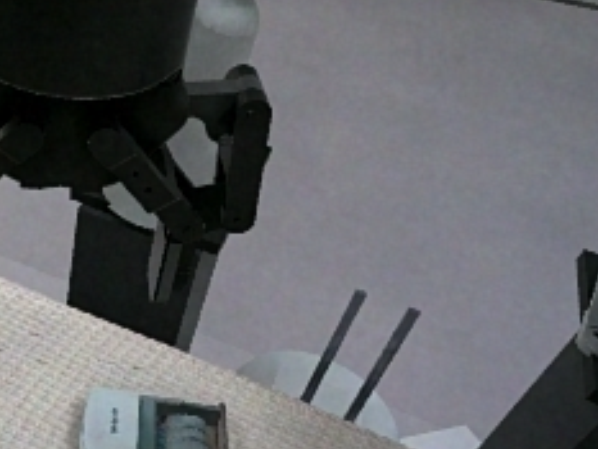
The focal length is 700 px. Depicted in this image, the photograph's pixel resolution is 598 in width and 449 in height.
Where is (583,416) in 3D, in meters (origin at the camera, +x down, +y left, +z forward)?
(0.170, -0.229, 0.760)

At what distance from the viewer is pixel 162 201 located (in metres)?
0.25

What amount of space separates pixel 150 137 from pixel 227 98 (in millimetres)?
29

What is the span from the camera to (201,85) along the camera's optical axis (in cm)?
24.4

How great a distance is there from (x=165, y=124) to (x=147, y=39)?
48 mm

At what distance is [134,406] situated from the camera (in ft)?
1.73

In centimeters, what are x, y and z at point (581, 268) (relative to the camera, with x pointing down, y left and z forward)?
(4.3, -26.1, 86.8)

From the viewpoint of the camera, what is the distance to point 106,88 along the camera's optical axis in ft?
0.64

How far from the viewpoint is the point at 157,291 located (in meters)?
0.29

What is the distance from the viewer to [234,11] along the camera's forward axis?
24.11 inches

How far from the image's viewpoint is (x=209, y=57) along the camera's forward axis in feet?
2.03

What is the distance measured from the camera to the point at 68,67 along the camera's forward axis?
18.5 centimetres

